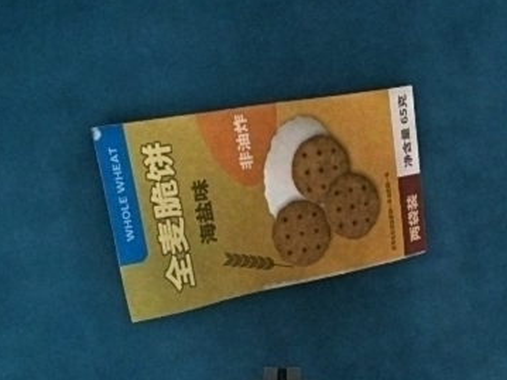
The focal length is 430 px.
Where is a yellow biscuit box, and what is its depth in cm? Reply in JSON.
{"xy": [321, 216], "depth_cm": 20.8}
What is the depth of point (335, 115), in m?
0.204
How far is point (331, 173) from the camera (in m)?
0.206
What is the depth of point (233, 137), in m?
0.193
